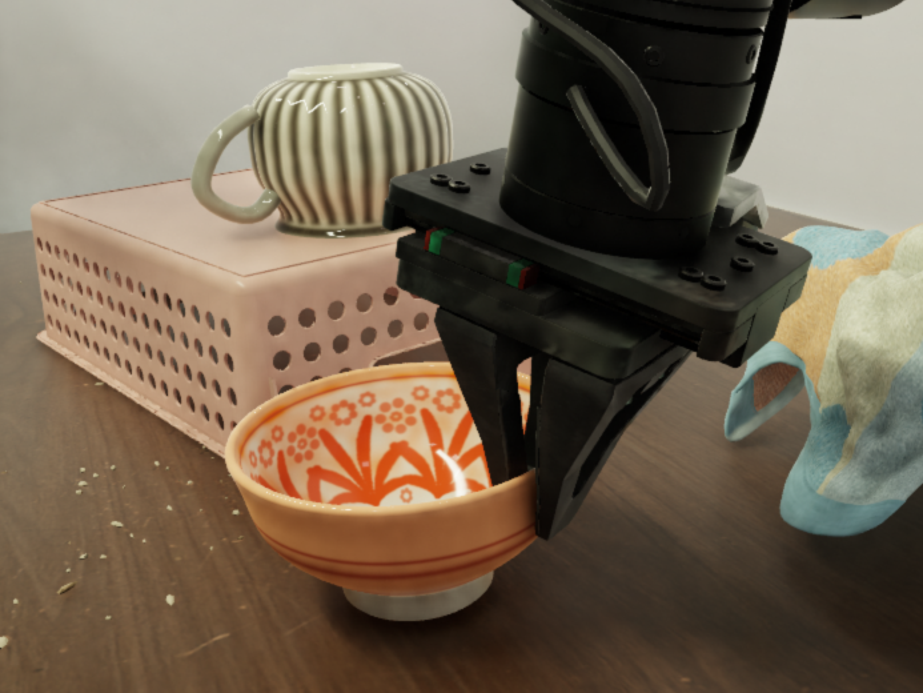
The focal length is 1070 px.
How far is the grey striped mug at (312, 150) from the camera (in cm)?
50.3
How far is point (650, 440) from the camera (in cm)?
48.1
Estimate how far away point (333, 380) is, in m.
0.394
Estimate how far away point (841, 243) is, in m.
0.446
